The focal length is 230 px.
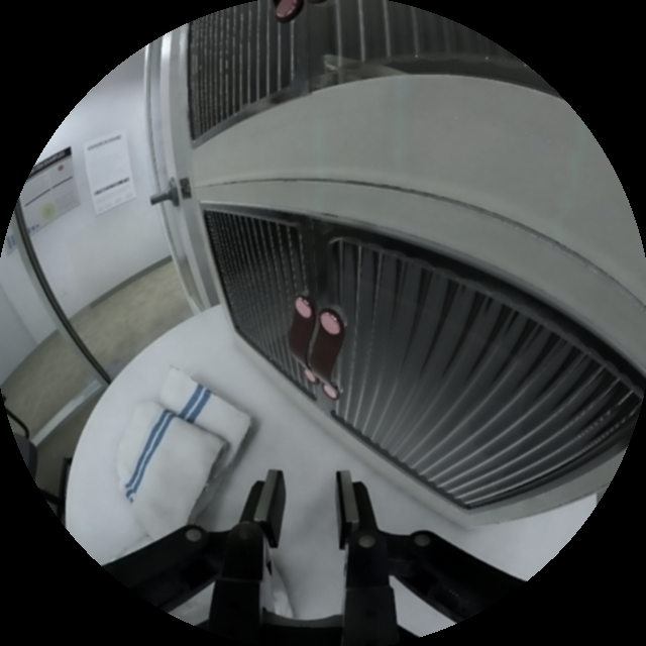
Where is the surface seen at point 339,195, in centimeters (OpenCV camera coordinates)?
(0.7, -5.5, 8.7)

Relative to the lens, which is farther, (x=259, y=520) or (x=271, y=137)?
(x=271, y=137)

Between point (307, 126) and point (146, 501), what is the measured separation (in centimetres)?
34.1

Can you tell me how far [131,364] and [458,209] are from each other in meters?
0.530

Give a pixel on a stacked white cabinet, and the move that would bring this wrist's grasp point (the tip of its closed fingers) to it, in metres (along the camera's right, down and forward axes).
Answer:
[494,412], offset (0.091, -0.034, -0.009)

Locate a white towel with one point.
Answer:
(180, 454)

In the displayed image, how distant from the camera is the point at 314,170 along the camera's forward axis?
88 millimetres

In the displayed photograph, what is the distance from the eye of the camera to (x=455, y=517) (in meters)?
0.148

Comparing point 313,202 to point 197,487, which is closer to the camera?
point 313,202

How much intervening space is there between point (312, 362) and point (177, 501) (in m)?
0.206

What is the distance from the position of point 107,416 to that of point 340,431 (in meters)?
0.403

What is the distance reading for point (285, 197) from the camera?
11.1 cm

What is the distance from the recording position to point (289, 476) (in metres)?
0.219

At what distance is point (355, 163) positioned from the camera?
0.073 m

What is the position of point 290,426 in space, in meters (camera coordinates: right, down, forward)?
(-0.042, 0.134, 0.271)

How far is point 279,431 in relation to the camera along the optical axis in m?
0.265

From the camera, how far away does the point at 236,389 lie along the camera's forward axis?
1.031 ft

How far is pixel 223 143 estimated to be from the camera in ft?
0.404

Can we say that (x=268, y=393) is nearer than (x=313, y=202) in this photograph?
No
